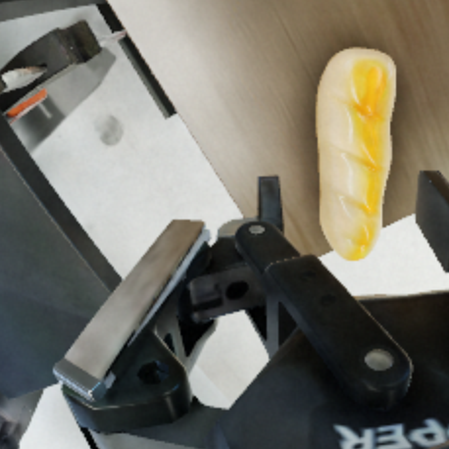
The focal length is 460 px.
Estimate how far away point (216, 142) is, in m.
0.21
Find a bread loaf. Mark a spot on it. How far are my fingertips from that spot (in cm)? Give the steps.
Where the fingertips would meet: pixel (348, 191), depth ≈ 16.8 cm
Bread loaf: pixel (348, 167), depth ≈ 19.1 cm
Forward = object depth − fingertip depth = 19.1 − 16.8 = 2.3 cm
Right of the fingertips ≈ 0.4 cm
Down from the fingertips ≈ -1.2 cm
Straight-line distance = √(forward² + right² + down²) = √(2.3² + 0.4² + (-1.2)²) = 2.6 cm
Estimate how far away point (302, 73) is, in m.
0.19
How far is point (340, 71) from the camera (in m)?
0.17
